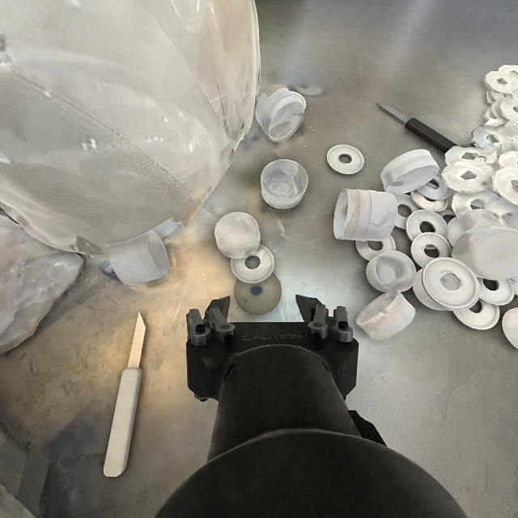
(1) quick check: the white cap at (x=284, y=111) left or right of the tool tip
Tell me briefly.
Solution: I'm going with right.
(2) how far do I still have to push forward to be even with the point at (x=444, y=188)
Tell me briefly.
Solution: 0.077 m.
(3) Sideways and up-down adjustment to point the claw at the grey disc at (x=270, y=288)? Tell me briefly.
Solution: The move is 0.010 m right and 0.003 m up.
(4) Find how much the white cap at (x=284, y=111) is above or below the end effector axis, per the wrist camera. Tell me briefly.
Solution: That's 0.257 m up, gripper frame.
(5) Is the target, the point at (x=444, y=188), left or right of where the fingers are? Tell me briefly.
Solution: That's right.
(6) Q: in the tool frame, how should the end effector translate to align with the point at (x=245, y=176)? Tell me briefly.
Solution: About 0.021 m left and 0.150 m up.
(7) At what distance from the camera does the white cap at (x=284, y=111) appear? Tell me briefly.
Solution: Maybe 0.331 m.
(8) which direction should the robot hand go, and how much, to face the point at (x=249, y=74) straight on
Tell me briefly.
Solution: It needs 0.014 m left and 0.249 m up.
